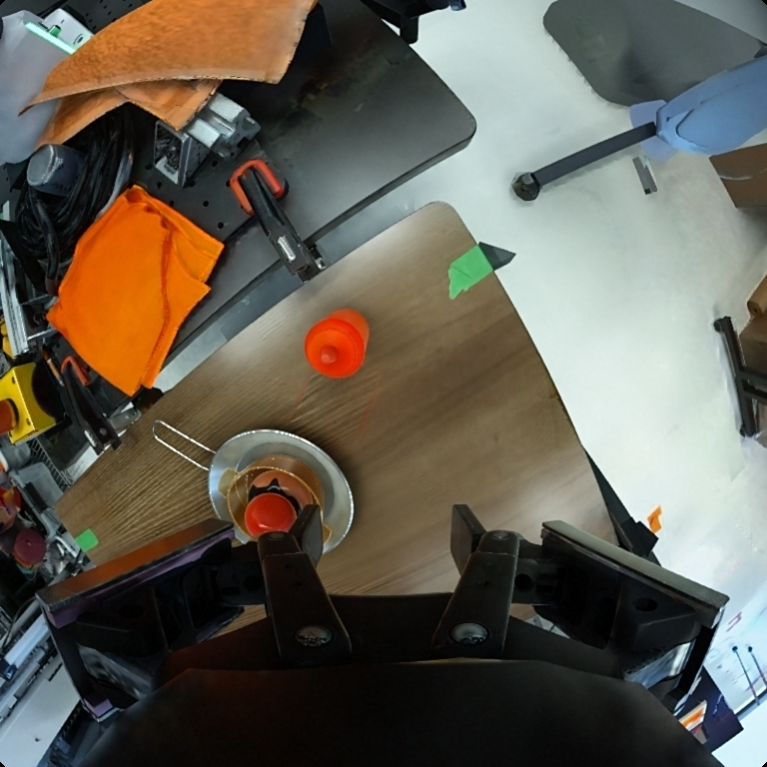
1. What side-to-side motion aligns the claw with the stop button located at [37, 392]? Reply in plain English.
The TCP must translate sideways to align with the stop button located at [37, 392], by 37.8 centimetres left.
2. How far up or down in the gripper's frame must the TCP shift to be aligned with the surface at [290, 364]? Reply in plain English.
The up/down offset of the surface at [290, 364] from the tool axis, in the end effector's frame, is 7.9 centimetres up.
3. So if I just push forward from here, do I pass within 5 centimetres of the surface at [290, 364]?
nope
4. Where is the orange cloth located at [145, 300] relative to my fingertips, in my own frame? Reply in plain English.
Using the gripper's own axes, the move from the fingertips to the orange cloth located at [145, 300] is 19.9 centimetres left, 13.2 centimetres up and 10.7 centimetres forward.
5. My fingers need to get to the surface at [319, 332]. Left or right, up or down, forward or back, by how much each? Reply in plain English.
The move that takes the tool tip to the surface at [319, 332], in its own frame, is 3.6 centimetres left, 8.9 centimetres up and 4.8 centimetres forward.
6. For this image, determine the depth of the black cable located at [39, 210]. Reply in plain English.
Relative to the camera, the black cable located at [39, 210] sits at a depth of 20.5 centimetres.
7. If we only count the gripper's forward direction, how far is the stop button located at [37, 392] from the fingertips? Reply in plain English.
Only counting the approach direction, the stop button located at [37, 392] is forward of the fingertip plane by 12.9 centimetres.
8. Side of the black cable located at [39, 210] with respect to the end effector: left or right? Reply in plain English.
In the photo, the black cable located at [39, 210] is found to the left of the gripper.
